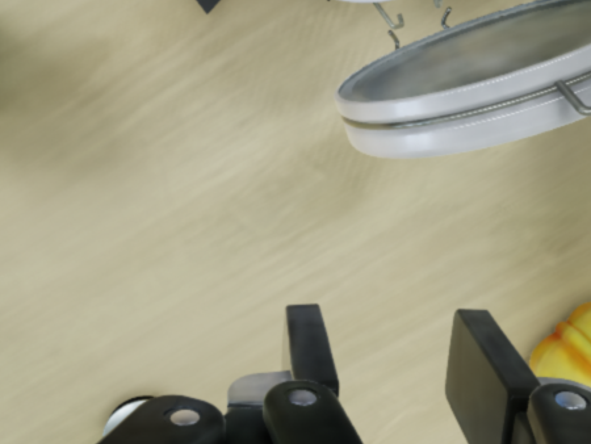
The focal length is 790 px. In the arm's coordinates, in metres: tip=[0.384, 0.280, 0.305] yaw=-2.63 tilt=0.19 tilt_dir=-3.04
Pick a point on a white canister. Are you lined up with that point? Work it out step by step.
White canister: pixel (556, 62)
Where the gripper would land: (210, 80)
Gap right in the image ≈ 0.047 m
Gap up in the image ≈ 0.055 m
Image right, in the arm's axes = (cos(yaw), sin(yaw)) = (cos(-2.63), sin(-2.63)) = (-0.872, -0.490)
Image up, in the arm's axes = (-sin(yaw), cos(yaw)) = (0.490, -0.872)
Move = gap right × image right + gap up × image up = 0.047 × (-0.872, -0.490) + 0.055 × (0.490, -0.872) = (-0.014, -0.071) m
New position = tip + move = (0.384, 0.280) + (-0.014, -0.071) = (0.370, 0.209) m
Length of the move = √((-0.014)² + (-0.071)²) = 0.072 m
Lined up (within 0.02 m)? 0.072 ≥ 0.02, so no
